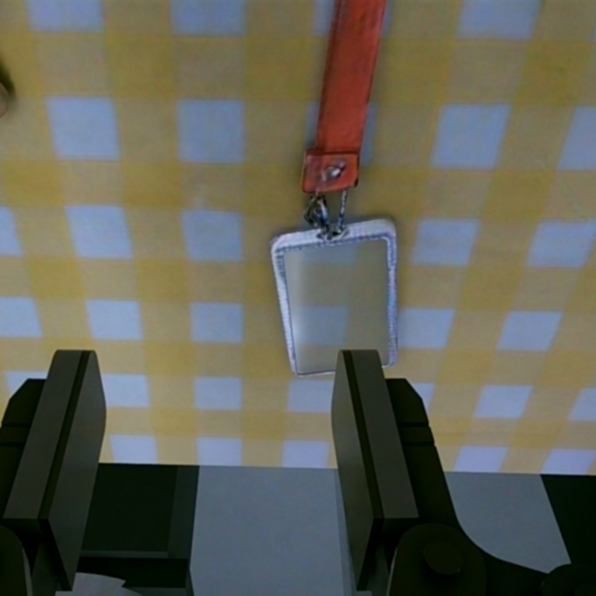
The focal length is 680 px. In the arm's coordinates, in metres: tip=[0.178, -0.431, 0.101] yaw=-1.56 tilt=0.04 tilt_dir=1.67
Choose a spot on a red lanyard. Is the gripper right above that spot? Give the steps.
Red lanyard: at (331, 288)
Going straight down, the gripper lands at: (245, 52)
Offset right in the image ≈ 0.044 m
Offset up in the image ≈ -0.116 m
Image right, in the arm's axes = (cos(yaw), sin(yaw)) = (cos(-1.56), sin(-1.56)) = (0.011, -1.000)
Image up, in the arm's axes = (-sin(yaw), cos(yaw)) = (1.000, 0.011)
Move = offset right × image right + offset up × image up = 0.044 × (0.011, -1.000) + (-0.116) × (1.000, 0.011) = (-0.116, -0.045) m
Goal = tip + move = (0.178, -0.431) + (-0.116, -0.045) = (0.062, -0.476) m
Length of the move = √((-0.116)² + (-0.045)²) = 0.124 m
Lined up (within 0.02 m)? 0.124 ≥ 0.02, so no
